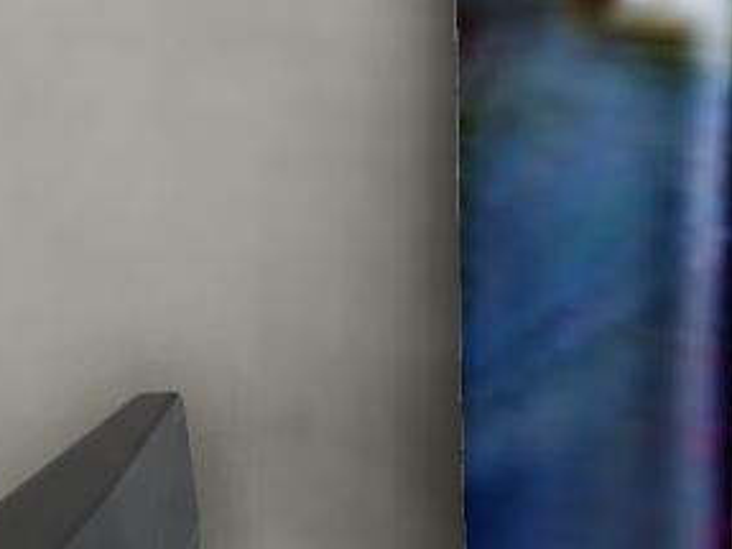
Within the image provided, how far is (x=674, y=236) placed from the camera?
0.098m

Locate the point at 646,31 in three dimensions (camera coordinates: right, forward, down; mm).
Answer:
(19, 95, -17)

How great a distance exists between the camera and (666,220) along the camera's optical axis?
3.84 inches

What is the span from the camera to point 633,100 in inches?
3.79

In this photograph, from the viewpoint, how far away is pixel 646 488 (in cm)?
10.1

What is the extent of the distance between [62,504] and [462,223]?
0.034 meters

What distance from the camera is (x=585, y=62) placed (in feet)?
0.316

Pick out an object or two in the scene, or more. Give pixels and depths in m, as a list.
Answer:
- blue lighter (587, 504): 0.101 m

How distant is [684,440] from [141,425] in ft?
0.123

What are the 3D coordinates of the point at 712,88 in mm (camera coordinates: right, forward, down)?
(24, 96, -13)

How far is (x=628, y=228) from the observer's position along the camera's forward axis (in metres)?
0.098

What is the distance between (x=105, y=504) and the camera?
3.16 inches

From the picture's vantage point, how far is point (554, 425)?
3.96 inches
